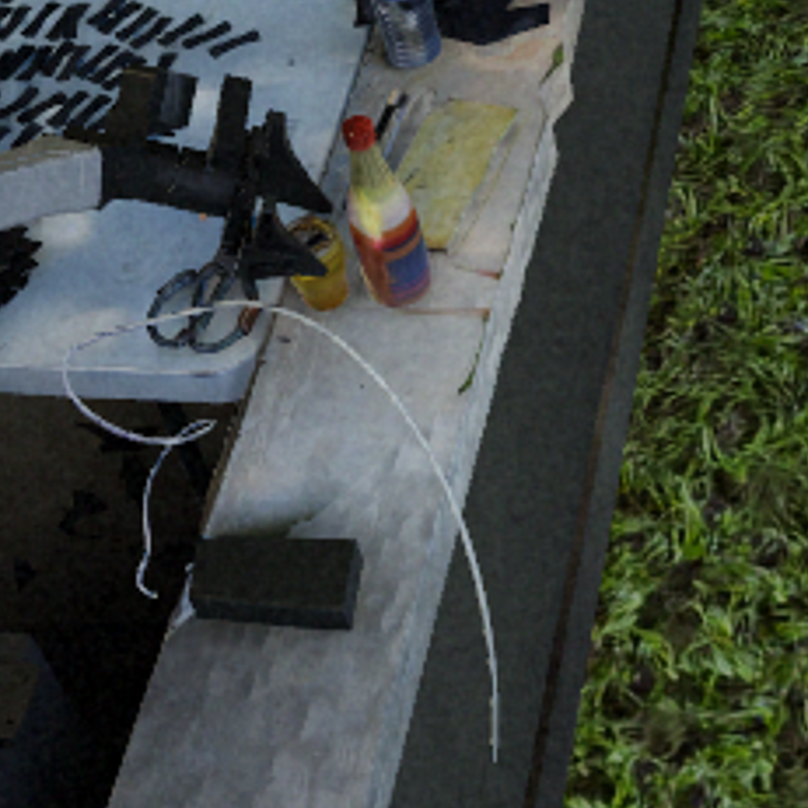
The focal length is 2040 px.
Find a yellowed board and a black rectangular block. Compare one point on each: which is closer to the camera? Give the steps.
Yellowed board: pixel (445, 176), depth ≈ 203.4 cm
Black rectangular block: pixel (236, 582), depth ≈ 168.2 cm
Depths: 168.2 < 203.4
Answer: black rectangular block
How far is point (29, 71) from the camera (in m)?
2.32
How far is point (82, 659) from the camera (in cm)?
243.1
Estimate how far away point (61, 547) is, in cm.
256.4
